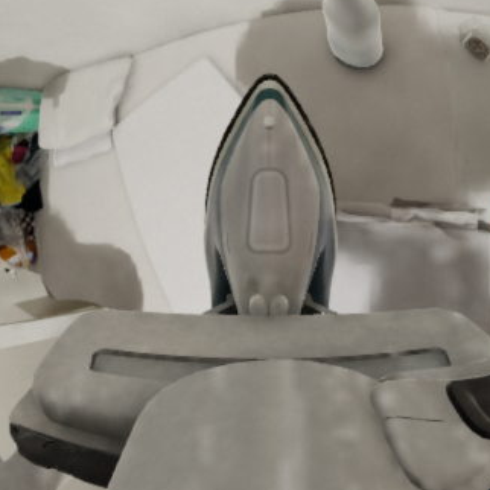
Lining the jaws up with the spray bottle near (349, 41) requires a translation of 10 centimeters to the right and 25 centimeters up.
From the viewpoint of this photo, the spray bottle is 31 centimeters away.
